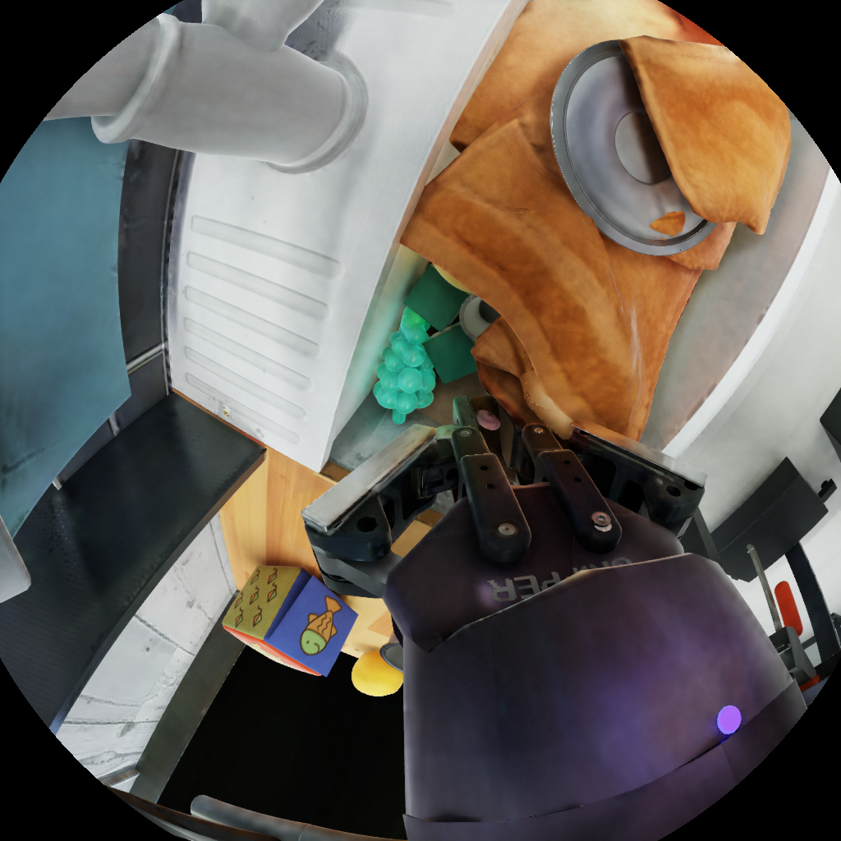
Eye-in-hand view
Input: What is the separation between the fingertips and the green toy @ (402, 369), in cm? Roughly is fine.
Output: Distance from the fingertips to the green toy @ (402, 369): 6 cm.
